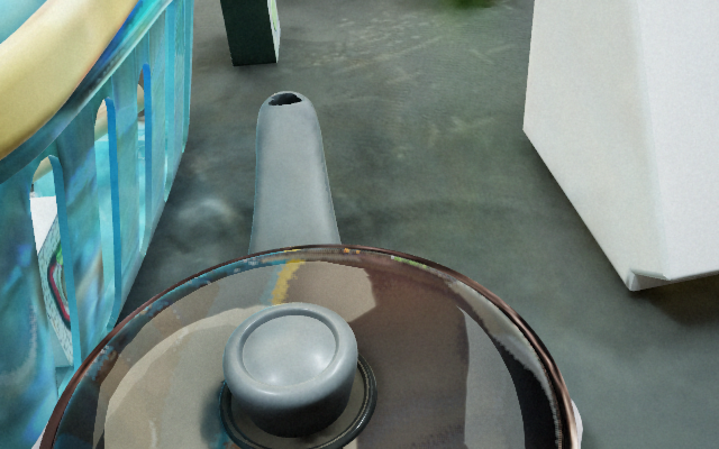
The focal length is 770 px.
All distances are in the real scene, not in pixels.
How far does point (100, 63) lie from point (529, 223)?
0.541 feet

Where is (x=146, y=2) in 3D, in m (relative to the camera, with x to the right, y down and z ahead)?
(-0.046, -0.048, 0.167)

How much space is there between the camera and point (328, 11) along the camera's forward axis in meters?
0.420

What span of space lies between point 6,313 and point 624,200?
166mm

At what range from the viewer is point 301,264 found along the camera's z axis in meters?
0.194

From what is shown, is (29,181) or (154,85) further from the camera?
(154,85)

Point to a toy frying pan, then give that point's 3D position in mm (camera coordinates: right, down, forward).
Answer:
[290, 202], at (-21, -7, 232)

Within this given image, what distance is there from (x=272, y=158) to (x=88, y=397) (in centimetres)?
10.2

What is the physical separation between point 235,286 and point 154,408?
39 millimetres

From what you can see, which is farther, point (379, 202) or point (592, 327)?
point (379, 202)

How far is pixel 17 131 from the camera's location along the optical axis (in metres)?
0.112

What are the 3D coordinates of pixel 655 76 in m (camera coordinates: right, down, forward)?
(0.078, -0.039, 0.202)

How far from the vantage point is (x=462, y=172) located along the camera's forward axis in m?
0.294

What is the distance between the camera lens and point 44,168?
0.263 metres

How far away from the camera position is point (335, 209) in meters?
0.282

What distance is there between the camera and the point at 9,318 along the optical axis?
157mm

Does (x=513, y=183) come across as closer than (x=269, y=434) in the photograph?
No

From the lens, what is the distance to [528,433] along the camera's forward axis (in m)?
0.151
